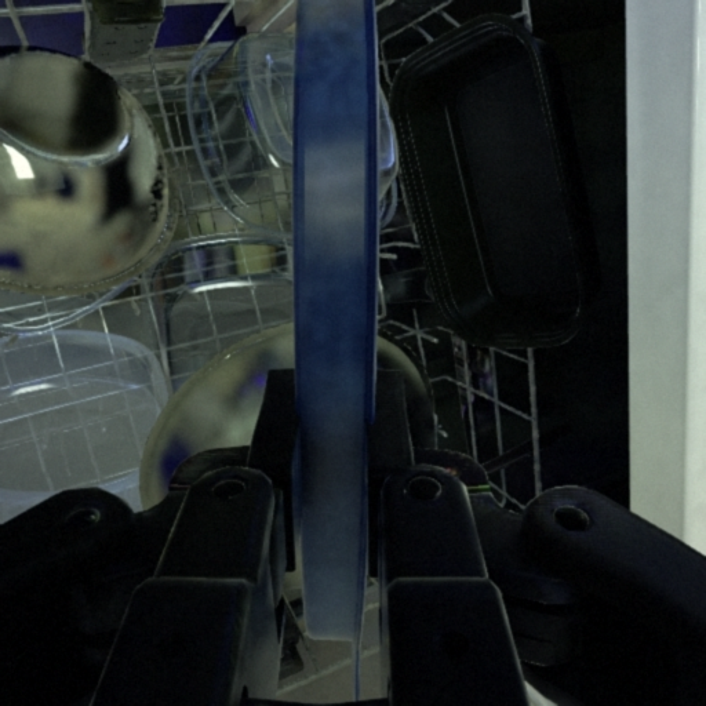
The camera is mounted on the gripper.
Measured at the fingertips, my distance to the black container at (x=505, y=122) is 429 mm.
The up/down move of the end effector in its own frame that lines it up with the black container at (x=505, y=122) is 22 mm up.
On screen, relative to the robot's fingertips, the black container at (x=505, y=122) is higher.
